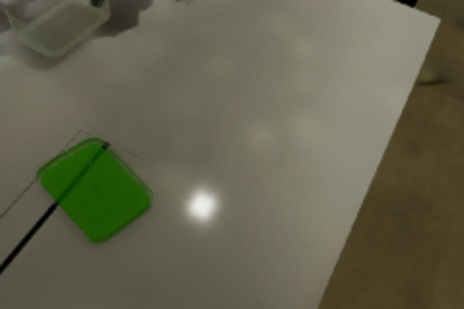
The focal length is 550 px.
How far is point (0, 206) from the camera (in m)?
1.159
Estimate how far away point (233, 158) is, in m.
1.327
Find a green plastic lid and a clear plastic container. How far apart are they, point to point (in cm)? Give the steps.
Green plastic lid: pixel (98, 208), depth ≈ 118.7 cm
Clear plastic container: pixel (63, 0), depth ≈ 156.4 cm
Difference in the image plane ≈ 57.0 cm
Depth difference = 156.4 − 118.7 = 37.7 cm
Straight-line distance = √(difference in the image plane² + depth difference²) = √(57.0² + 37.7²) = 68.3 cm
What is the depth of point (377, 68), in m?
1.598
